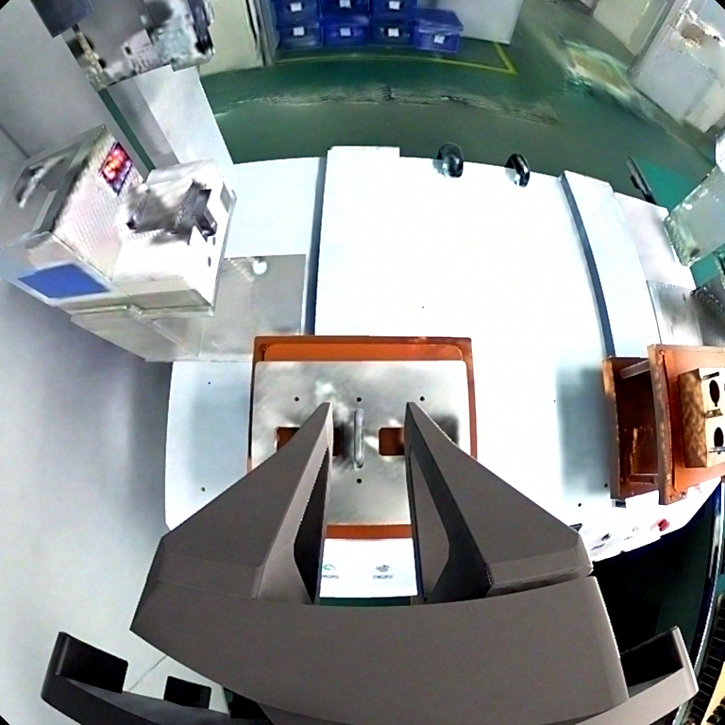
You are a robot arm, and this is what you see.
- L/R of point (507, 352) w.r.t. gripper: Right
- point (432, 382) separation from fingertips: 11.6 centimetres
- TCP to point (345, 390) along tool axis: 8.9 centimetres
